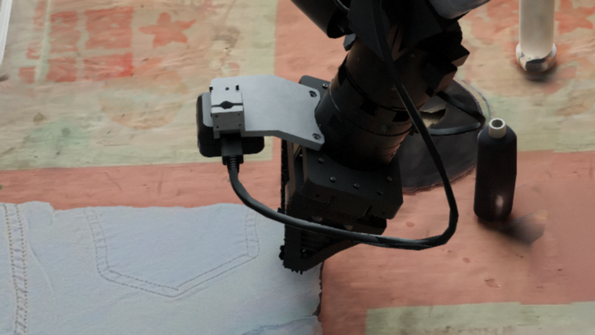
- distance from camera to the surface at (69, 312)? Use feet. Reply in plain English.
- The surface at (69, 312) appears at a camera distance of 5.2 ft.
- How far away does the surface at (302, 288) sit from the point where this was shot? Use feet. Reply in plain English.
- Along the camera's viewing axis, the surface at (302, 288) is 5.2 ft out.
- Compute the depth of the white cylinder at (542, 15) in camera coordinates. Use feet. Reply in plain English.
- The z-distance from the camera to the white cylinder at (542, 15) is 5.5 ft.
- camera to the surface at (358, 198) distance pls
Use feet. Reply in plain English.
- The camera's distance to the surface at (358, 198) comes out to 4.9 ft.
